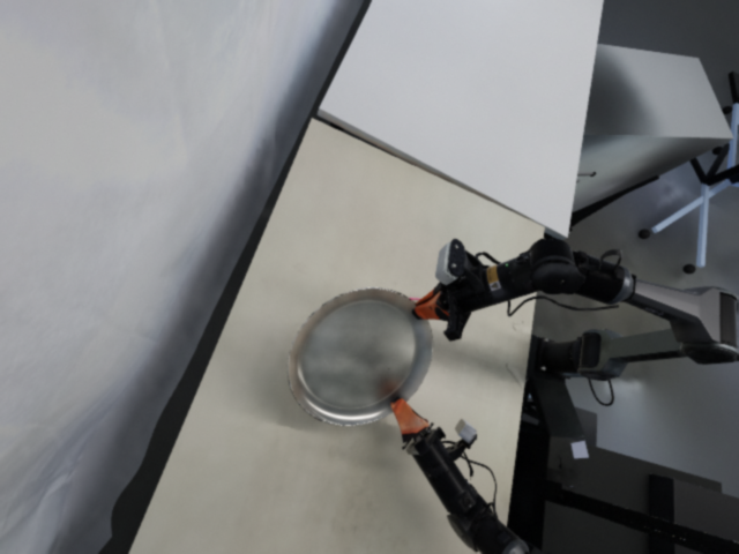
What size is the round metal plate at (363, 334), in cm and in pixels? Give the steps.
Real span ≈ 24.7 cm
Edge pixels: (298, 403), (414, 315)
Apparent span = √((414 − 298)² + (403 − 315)²) = 146 px
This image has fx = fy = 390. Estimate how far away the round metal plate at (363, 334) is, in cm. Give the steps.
Distance = focal length × real span ÷ apparent span = 390 × 24.7 ÷ 146 = 66.0 cm
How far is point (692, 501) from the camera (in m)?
1.018
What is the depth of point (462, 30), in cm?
118.8
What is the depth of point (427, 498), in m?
0.791
